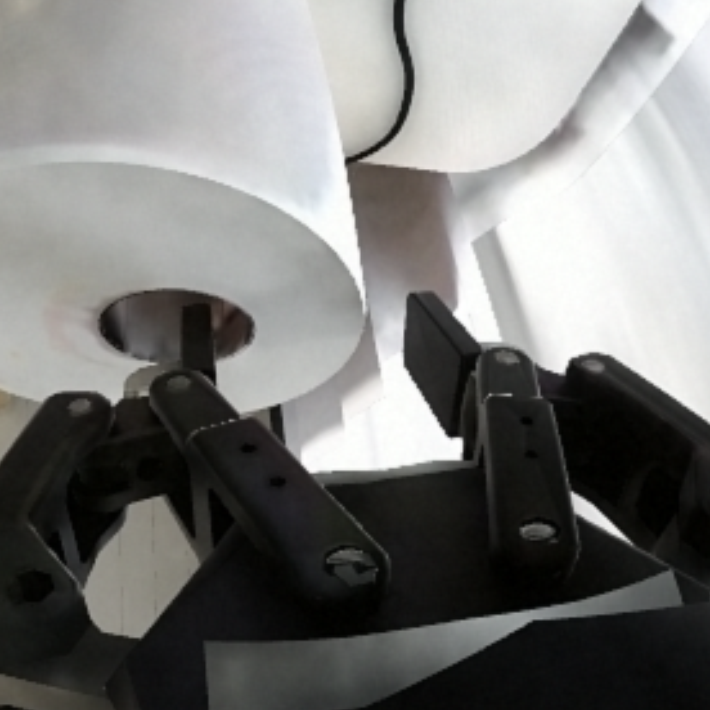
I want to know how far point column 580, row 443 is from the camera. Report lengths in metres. 0.136
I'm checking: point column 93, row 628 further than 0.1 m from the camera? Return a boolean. False
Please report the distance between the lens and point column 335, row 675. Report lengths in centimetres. 6.6
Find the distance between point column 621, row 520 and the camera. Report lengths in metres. 0.125
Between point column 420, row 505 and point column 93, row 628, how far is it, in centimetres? 5.0
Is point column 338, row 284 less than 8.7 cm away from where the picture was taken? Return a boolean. False
